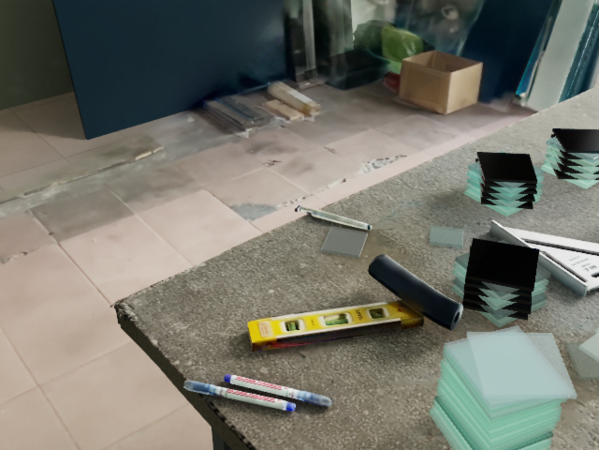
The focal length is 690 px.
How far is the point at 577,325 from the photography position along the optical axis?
3.060ft

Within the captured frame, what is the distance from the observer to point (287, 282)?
3.298 ft

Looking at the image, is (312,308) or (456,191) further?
(456,191)

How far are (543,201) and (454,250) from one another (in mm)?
239

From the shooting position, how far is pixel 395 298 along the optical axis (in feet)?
3.21

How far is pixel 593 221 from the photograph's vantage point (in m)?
1.15

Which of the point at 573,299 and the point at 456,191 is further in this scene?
the point at 456,191

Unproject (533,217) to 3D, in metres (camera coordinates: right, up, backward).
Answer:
(0.395, 0.012, -1.159)

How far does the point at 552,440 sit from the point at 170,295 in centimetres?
53.0

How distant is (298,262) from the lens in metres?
1.05

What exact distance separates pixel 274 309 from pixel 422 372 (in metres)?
0.22

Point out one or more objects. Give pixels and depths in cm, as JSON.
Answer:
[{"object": "yellow spirit level", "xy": [337, 322], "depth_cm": 91.6}, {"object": "large glass square", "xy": [524, 377], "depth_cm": 71.1}, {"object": "white triangle square", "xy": [575, 262], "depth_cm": 103.5}, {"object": "glass plate", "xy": [456, 410], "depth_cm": 75.5}, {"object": "dark square", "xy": [506, 272], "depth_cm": 93.0}]

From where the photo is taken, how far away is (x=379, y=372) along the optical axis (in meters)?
0.86

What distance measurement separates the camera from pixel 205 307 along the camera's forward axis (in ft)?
3.14

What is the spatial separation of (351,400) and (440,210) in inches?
18.25

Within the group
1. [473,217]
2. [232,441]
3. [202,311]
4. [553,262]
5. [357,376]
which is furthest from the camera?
[473,217]

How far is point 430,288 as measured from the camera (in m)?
0.92

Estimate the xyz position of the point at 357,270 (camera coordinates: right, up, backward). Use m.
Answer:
(0.088, -0.068, -1.032)
